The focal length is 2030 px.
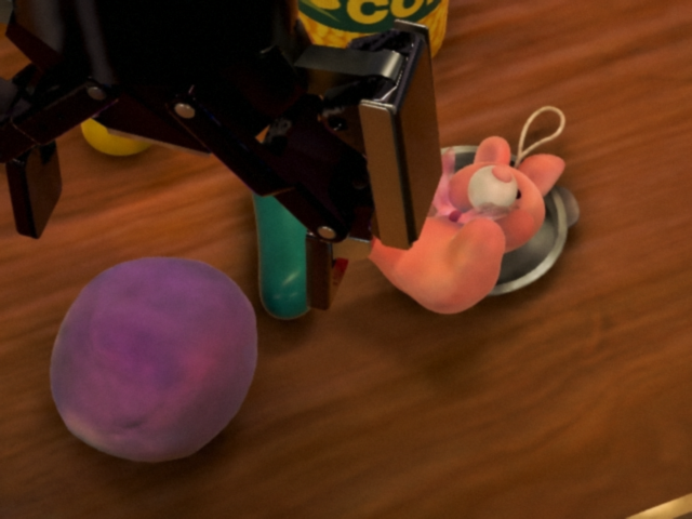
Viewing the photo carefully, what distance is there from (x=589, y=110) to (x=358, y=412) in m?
0.16

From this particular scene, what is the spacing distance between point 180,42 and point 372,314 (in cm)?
22.0

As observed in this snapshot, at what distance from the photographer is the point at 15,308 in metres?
0.69

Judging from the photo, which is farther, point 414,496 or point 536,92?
point 536,92

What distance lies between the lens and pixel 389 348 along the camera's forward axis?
0.69m

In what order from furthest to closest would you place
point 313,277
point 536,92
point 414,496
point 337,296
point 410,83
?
point 536,92 → point 337,296 → point 414,496 → point 313,277 → point 410,83

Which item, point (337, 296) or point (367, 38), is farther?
point (337, 296)

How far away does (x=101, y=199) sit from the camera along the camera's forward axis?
720mm

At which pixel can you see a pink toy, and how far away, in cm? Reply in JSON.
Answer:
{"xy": [494, 216], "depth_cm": 66.8}

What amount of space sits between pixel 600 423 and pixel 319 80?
19.7 cm

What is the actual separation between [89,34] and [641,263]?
0.28 metres

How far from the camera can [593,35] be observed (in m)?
0.77

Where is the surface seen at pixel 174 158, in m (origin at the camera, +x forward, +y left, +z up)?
(0.732, 0.062, 0.037)

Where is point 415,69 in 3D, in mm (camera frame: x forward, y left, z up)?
(523, -18, 49)

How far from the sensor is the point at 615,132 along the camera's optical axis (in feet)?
2.44

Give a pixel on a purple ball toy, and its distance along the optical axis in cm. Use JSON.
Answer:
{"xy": [184, 324], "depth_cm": 62.2}

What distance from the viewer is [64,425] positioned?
2.178 feet

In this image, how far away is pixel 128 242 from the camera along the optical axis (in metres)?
0.71

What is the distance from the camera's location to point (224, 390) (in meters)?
0.63
